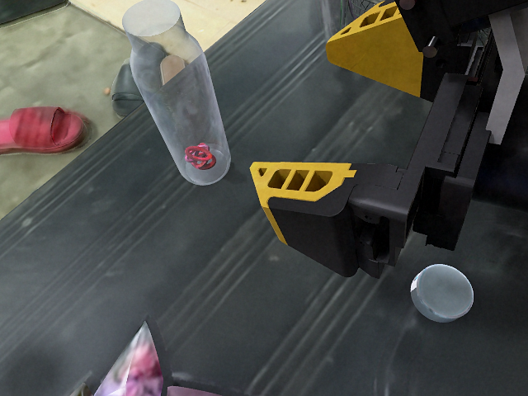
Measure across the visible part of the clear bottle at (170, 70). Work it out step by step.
Real size ≈ 13.8 cm
Endpoints: (137, 2), (223, 177)
Size in the image = √((223 - 137)² + (177 - 2)²) = 195 px
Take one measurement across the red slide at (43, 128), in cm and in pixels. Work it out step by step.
Real size ≈ 10.8 cm
Endpoints: (43, 106), (43, 154)
Size in the image = 154 - 106 = 48 px
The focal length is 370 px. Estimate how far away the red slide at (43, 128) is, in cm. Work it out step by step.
Distance from the camera = focal length · real size / size in the image = 370 · 10.8 / 48 = 83.3 cm
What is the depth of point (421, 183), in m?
0.14
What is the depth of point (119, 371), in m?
0.23
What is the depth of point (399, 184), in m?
0.13
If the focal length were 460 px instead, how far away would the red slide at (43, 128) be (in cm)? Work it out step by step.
Distance from the camera = focal length · real size / size in the image = 460 · 10.8 / 48 = 103.5 cm
